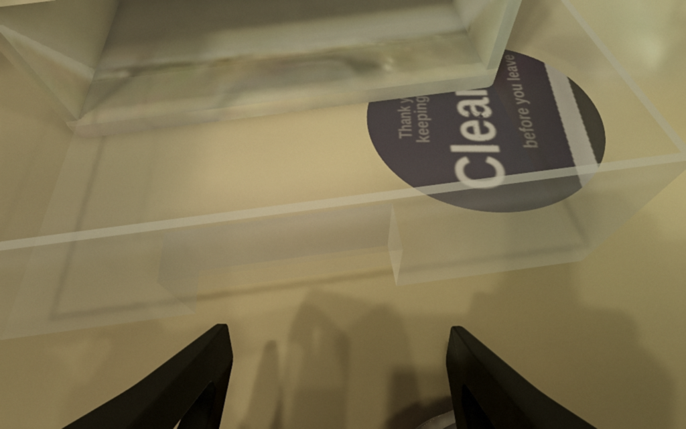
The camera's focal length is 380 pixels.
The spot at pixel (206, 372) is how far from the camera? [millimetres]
89 mm
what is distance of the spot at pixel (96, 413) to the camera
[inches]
2.5 in
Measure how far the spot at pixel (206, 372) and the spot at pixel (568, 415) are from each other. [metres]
0.075 m
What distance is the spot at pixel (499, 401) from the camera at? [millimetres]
73 mm
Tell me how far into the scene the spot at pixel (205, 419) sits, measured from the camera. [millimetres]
91 mm
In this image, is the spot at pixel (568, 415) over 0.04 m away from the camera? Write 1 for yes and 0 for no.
1
